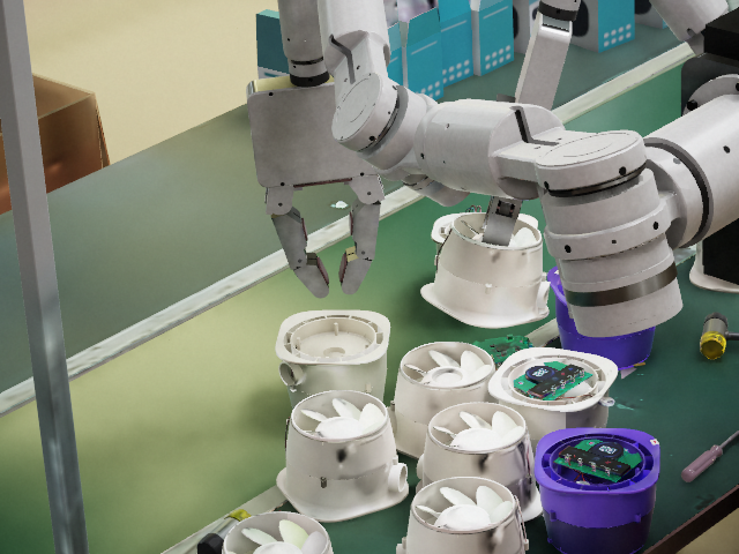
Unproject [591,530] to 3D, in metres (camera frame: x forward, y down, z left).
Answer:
(2.747, 0.280, -0.246)

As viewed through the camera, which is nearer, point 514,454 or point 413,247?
point 514,454

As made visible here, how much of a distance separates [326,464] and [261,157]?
376mm

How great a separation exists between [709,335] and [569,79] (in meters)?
0.963

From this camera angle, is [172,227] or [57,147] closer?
[172,227]

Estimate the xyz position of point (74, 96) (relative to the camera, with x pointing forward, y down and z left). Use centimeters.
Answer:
(413.7, -30.1, 49.1)

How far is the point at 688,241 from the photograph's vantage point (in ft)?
7.845

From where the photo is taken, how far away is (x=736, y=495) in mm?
2899

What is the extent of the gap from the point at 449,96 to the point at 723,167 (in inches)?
65.41

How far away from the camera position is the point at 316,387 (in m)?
3.055

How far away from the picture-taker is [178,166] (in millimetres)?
3809

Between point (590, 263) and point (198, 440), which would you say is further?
point (198, 440)

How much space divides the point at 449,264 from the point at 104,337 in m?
0.539

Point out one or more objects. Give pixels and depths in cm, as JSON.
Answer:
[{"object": "teal box", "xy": [497, 16], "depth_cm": 405.9}]

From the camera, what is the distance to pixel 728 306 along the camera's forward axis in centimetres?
330.5

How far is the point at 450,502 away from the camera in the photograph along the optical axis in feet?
9.119

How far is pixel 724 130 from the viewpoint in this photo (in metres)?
2.389

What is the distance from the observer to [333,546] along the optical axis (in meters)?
2.830
